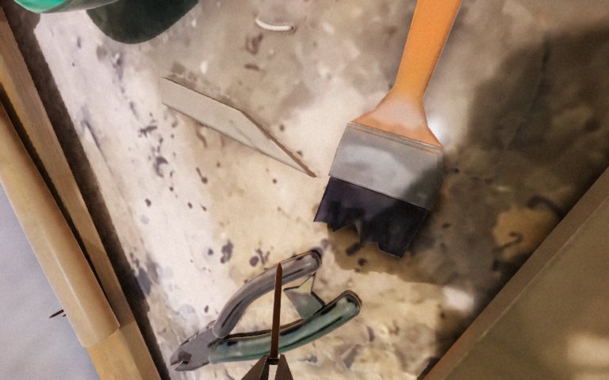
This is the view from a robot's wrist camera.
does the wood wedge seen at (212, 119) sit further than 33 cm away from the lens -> no
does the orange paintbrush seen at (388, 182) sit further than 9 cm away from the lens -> yes
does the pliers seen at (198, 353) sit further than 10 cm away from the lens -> yes
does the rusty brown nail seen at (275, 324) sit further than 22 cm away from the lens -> no
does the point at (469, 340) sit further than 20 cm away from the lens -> no
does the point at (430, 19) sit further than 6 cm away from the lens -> yes
